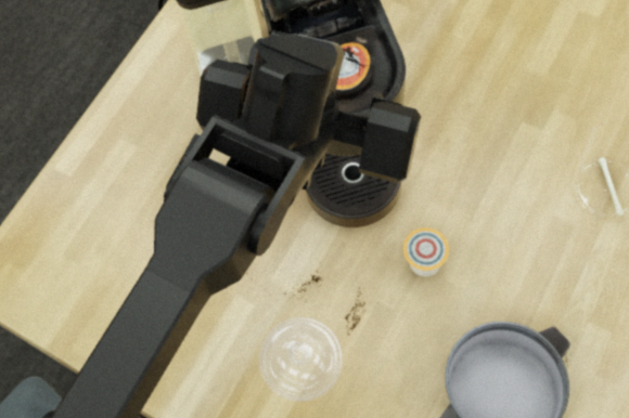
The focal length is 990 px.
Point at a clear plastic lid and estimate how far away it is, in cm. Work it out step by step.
Location: (313, 360)
Edges: (300, 317), (300, 401)
Span in pixels = 401 − 317 = 84 px
Physical span ≈ 9.2 cm
Depth = focal length × physical span ÷ span in pixels = 990 × 9.2 ÷ 84 = 108.4 cm
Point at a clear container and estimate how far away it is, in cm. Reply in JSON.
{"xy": [625, 159], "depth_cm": 116.5}
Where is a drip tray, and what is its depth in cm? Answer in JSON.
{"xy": [392, 201], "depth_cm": 116.1}
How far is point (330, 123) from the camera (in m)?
0.804
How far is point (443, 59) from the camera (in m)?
1.282
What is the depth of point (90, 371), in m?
0.621
